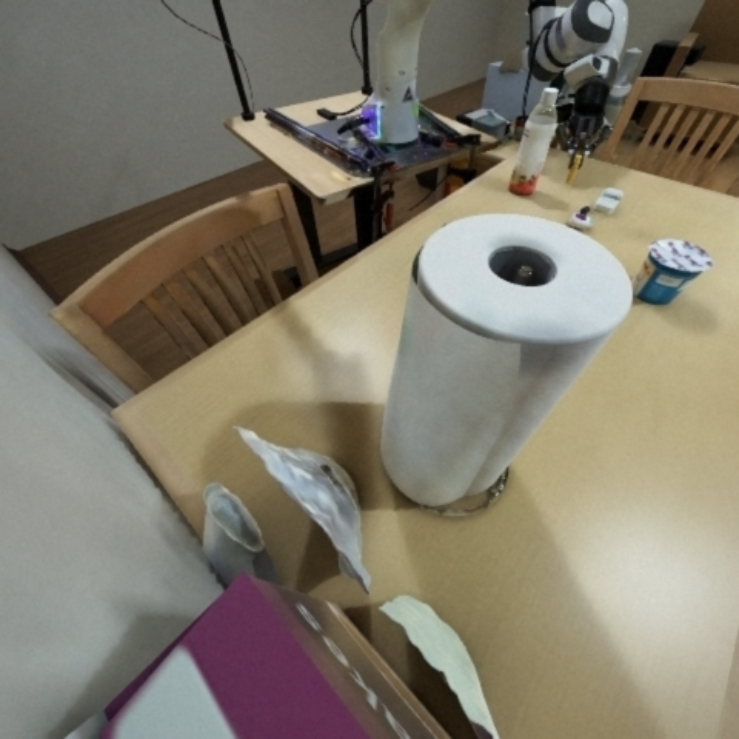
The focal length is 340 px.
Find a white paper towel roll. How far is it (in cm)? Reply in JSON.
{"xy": [479, 371], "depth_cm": 20.4}
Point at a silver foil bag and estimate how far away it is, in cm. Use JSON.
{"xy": [310, 476], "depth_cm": 29.8}
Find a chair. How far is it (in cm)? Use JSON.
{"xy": [721, 96], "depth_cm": 107.7}
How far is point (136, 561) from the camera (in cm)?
23.3
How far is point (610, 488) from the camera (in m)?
0.414
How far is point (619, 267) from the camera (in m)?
0.214
